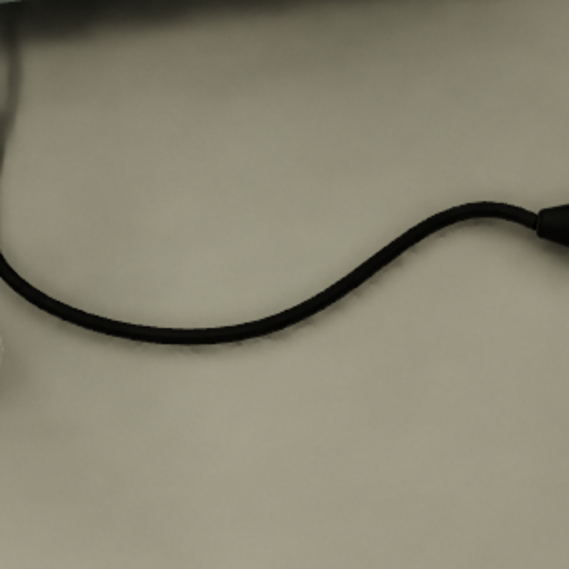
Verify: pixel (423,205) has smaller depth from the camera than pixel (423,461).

No.

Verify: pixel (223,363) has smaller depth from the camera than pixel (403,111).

Yes.

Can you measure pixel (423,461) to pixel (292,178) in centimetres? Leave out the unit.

12.9

